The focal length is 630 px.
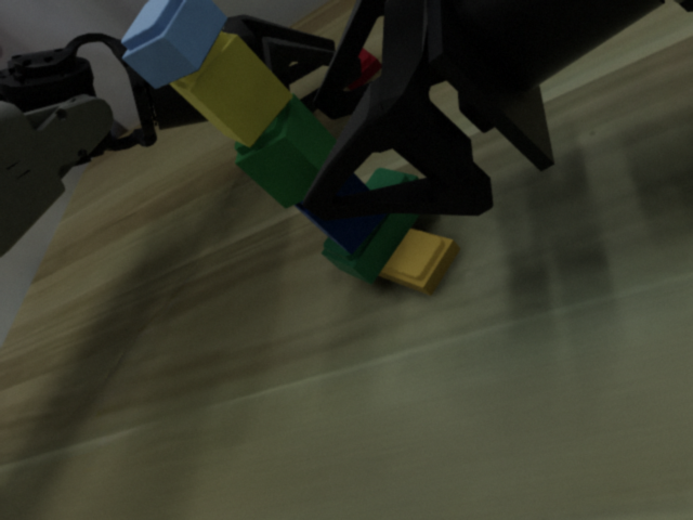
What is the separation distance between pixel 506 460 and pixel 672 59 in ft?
0.75

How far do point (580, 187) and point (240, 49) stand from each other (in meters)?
0.18

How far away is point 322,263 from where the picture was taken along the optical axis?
41.8 centimetres

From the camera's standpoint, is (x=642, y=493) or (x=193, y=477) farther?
(x=193, y=477)

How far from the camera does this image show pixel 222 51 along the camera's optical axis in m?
0.27

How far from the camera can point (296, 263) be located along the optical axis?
436 mm

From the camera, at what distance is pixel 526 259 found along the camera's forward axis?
31.9 cm

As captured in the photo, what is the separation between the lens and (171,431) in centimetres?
41.7

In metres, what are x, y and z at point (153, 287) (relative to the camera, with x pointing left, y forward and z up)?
(0.166, 0.541, -0.024)

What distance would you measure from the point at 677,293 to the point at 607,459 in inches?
2.98

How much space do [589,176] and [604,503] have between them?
0.16 m

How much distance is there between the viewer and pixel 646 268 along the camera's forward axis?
0.911ft

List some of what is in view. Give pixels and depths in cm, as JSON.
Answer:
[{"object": "light blue square brick", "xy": [161, 50], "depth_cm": 25.4}, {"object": "yellow long flat block", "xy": [428, 267], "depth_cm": 34.1}, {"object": "yellow square brick", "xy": [249, 89], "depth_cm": 28.0}]

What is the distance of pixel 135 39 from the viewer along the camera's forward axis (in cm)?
25.7

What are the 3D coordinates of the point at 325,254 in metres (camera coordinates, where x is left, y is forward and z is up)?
(0.012, 0.366, 0.003)

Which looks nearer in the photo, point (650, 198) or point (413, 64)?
point (413, 64)

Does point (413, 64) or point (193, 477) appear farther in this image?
point (193, 477)

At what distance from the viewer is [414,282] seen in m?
0.34
